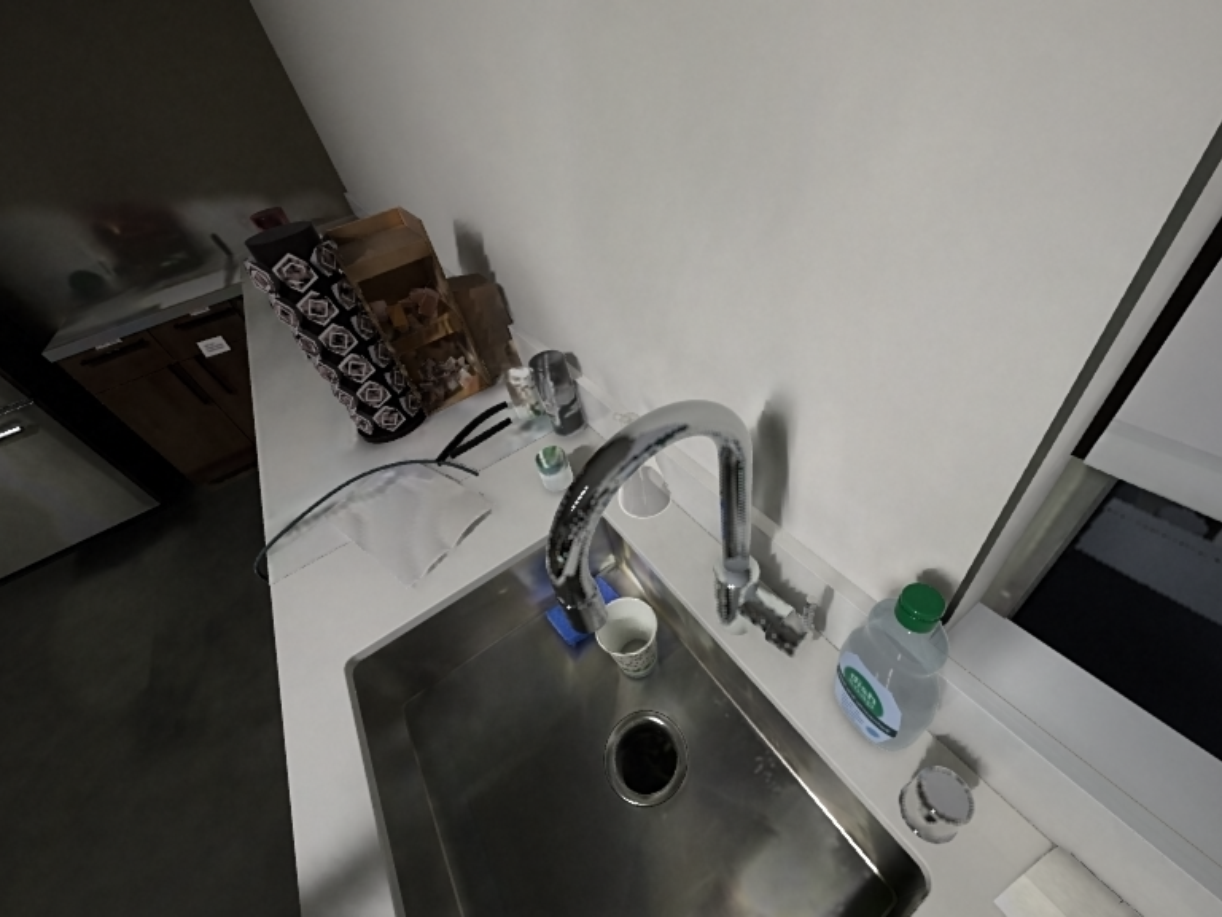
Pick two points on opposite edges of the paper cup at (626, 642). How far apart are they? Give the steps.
Real size ≈ 11.3 cm
Opposite edges: (626, 597), (626, 673)
Size in pixels = 673 − 597 = 76 px
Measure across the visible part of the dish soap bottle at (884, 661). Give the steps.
Real size ≈ 9.0 cm
Opposite edges: (840, 650), (936, 675)
Size in pixels = √((936 − 840)² + (675 − 650)²) = 99 px
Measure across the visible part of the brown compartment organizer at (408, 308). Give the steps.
Real size ≈ 15.8 cm
Opposite edges: (375, 327), (448, 284)
Size in pixels = √((448 − 375)² + (327 − 284)²) = 85 px
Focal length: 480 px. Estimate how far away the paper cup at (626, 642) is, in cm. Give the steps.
Distance from the camera = focal length × real size / size in pixels = 480 × 11.3 / 76 = 71.4 cm
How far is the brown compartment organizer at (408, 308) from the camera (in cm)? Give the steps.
Distance from the camera = focal length × real size / size in pixels = 480 × 15.8 / 85 = 89.2 cm
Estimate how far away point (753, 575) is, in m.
0.520
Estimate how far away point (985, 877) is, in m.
0.402
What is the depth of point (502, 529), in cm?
77.6
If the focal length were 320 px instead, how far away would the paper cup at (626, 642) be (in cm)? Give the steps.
Distance from the camera = focal length × real size / size in pixels = 320 × 11.3 / 76 = 47.6 cm
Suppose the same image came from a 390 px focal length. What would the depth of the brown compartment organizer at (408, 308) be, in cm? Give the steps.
Distance from the camera = focal length × real size / size in pixels = 390 × 15.8 / 85 = 72.5 cm
